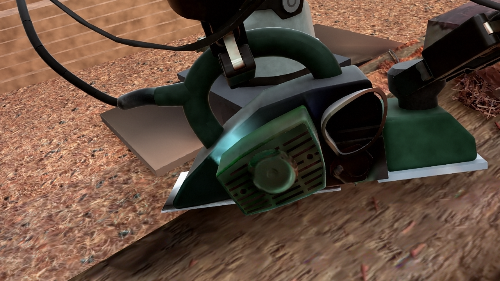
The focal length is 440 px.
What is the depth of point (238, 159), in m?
0.384
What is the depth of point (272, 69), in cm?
71.3
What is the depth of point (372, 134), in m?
0.415
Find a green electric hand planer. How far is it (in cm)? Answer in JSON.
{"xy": [283, 130], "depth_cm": 37.4}
